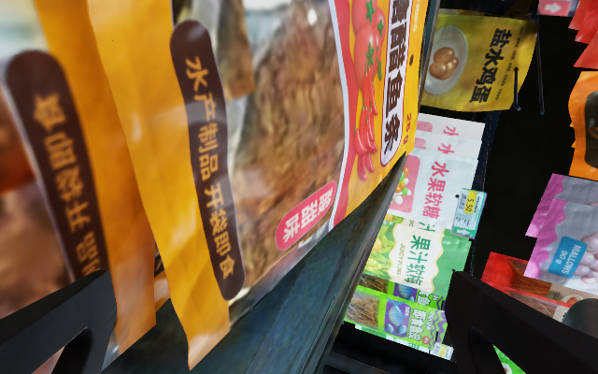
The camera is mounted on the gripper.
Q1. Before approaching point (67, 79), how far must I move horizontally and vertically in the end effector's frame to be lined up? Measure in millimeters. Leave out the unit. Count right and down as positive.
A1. (-56, -50)

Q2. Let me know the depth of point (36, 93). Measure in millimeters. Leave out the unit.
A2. 109

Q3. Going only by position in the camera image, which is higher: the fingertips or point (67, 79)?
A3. point (67, 79)

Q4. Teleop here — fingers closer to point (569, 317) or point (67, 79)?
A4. point (67, 79)

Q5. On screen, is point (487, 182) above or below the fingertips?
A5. above

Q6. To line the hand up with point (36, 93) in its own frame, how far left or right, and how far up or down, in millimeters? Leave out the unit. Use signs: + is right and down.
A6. (-61, -48)

